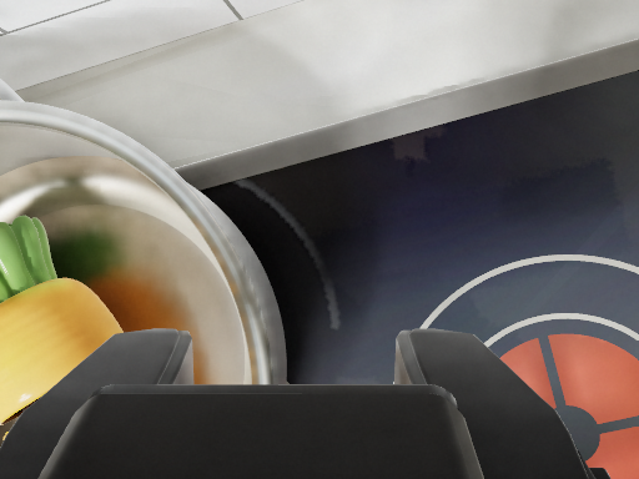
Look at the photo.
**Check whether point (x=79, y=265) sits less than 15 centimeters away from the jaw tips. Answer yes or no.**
yes

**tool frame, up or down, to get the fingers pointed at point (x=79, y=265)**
down

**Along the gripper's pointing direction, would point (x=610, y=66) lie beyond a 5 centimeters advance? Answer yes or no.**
yes

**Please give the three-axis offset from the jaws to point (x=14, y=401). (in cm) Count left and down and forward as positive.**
6.4, 2.6, 3.7

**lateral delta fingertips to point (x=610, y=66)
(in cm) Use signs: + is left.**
-7.7

